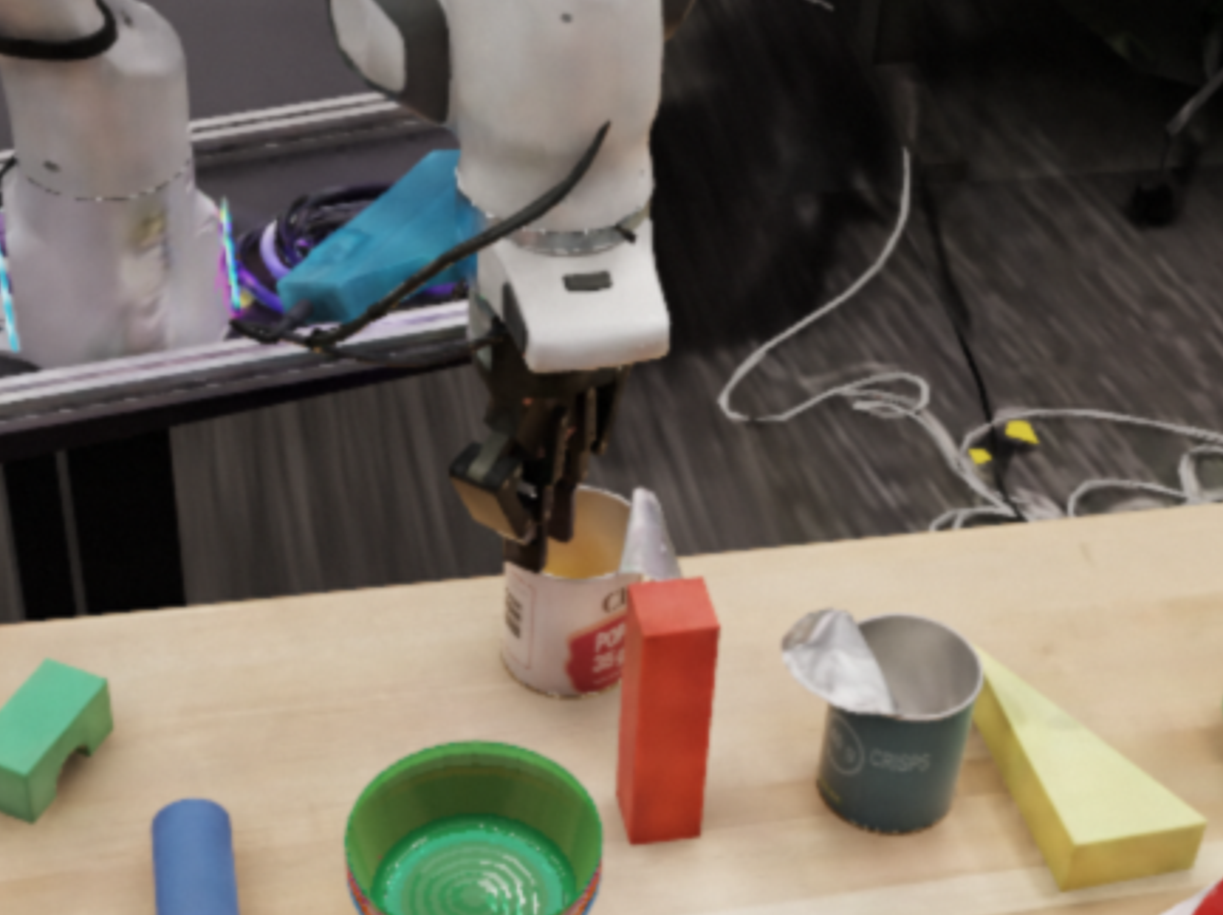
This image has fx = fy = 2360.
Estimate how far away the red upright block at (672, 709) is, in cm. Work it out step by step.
Actual size ≈ 4.6 cm
Edges: (621, 707), (711, 712)
Size in pixels = √((711 − 621)² + (712 − 707)²) = 90 px
Distance from the camera = focal length × actual size / size in pixels = 2360 × 4.6 / 90 = 120.6 cm
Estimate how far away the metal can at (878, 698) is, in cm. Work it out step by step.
Actual size ≈ 11.3 cm
Edges: (869, 832), (884, 613)
Size in pixels = √((884 − 869)² + (832 − 613)²) = 220 px
Distance from the camera = focal length × actual size / size in pixels = 2360 × 11.3 / 220 = 121.2 cm
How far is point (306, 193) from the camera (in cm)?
173.2
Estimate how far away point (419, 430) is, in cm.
300.8
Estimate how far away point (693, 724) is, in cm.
114.4
